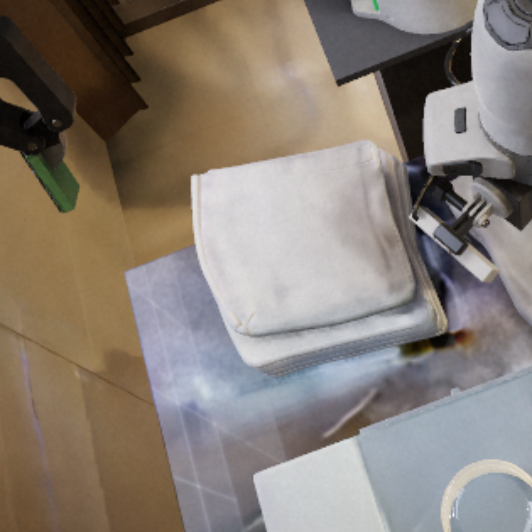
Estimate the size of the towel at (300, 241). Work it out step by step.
True size ~ 18.0 cm
Edges: (199, 262), (396, 223)
Apparent size = sqrt((396 - 199)**2 + (262 - 223)**2) = 201 px
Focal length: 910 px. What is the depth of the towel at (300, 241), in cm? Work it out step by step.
Depth = focal length * true size / apparent size = 910 * 18.0 / 201 = 81.5 cm
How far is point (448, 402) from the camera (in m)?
0.69
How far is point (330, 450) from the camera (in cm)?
68.9
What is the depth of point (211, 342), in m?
0.89
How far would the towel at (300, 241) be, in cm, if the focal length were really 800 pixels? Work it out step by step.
Depth = focal length * true size / apparent size = 800 * 18.0 / 201 = 71.6 cm
